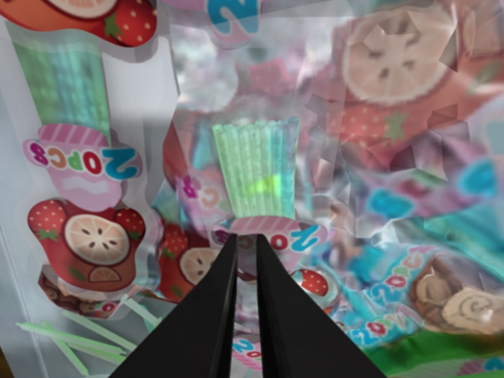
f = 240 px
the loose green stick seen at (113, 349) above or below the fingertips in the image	below
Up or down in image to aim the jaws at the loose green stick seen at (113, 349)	down
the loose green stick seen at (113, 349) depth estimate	18.2 centimetres
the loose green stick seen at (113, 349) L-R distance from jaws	10.3 centimetres to the left
